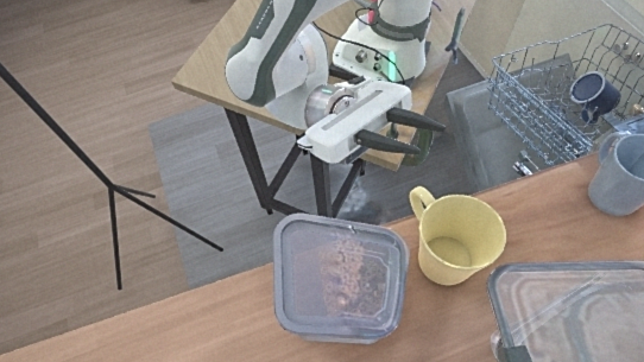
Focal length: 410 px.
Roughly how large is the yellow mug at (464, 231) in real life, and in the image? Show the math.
Actual span ≈ 11.2 cm
Edge pixels: (419, 238), (504, 225)
Apparent span = √((504 - 419)² + (238 - 225)²) = 86 px
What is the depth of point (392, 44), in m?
0.899
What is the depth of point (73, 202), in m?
1.868
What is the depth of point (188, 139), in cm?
197.3
